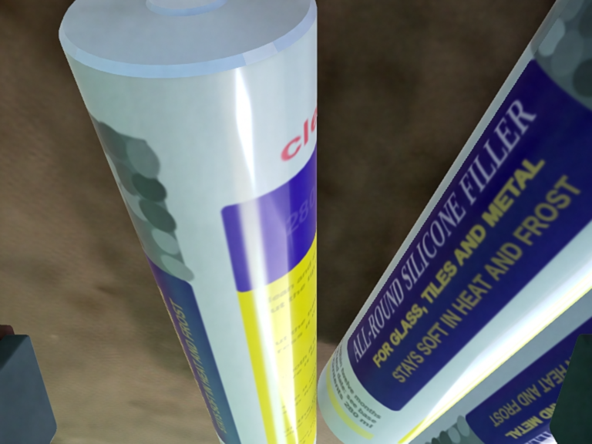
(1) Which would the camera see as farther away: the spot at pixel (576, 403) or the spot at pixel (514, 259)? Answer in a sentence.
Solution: Between the spot at pixel (576, 403) and the spot at pixel (514, 259), the more distant from the lens is the spot at pixel (514, 259).
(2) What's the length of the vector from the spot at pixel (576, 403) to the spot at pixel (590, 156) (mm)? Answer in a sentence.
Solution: The distance from the spot at pixel (576, 403) to the spot at pixel (590, 156) is 48 mm.
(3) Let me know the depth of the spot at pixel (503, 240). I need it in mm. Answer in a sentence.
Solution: Relative to the camera, the spot at pixel (503, 240) sits at a depth of 113 mm.
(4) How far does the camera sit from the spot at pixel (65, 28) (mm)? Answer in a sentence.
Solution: Relative to the camera, the spot at pixel (65, 28) sits at a depth of 84 mm.
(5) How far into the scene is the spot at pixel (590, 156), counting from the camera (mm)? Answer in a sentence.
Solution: From where the picture was taken, the spot at pixel (590, 156) is about 93 mm away.
